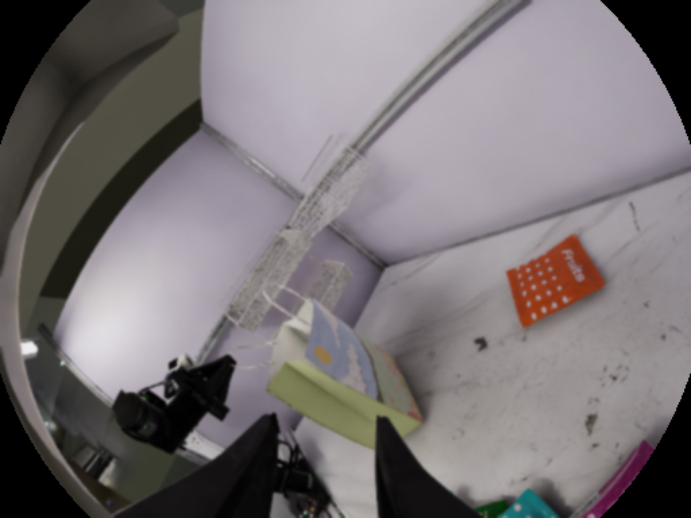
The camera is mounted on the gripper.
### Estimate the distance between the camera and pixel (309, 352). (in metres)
Roughly 0.317 m from the viewpoint.

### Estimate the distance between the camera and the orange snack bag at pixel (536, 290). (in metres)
Roughly 0.318 m from the viewpoint.

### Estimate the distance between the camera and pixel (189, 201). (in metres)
Roughly 0.728 m from the viewpoint.

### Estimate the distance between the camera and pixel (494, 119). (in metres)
Roughly 0.333 m from the viewpoint.

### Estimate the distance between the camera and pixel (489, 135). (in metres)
Roughly 0.365 m from the viewpoint.

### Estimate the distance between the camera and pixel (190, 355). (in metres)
Roughly 0.656 m from the viewpoint.

